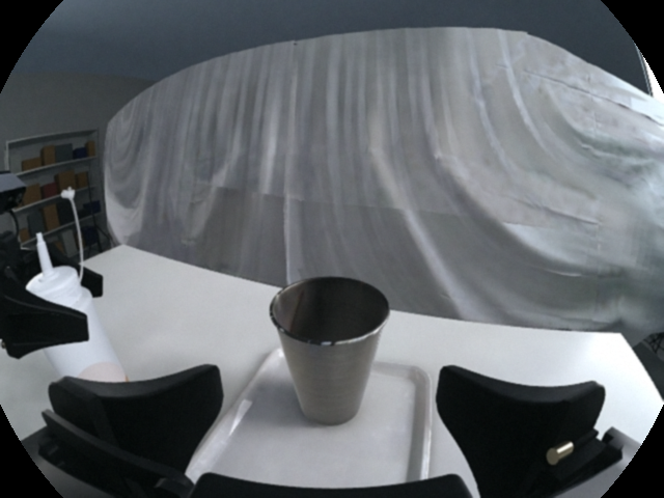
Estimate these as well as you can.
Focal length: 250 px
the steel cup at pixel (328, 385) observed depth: 16.2 centimetres.
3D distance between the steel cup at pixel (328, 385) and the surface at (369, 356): 3.7 centimetres.
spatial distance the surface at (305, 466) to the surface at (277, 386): 9.9 centimetres.
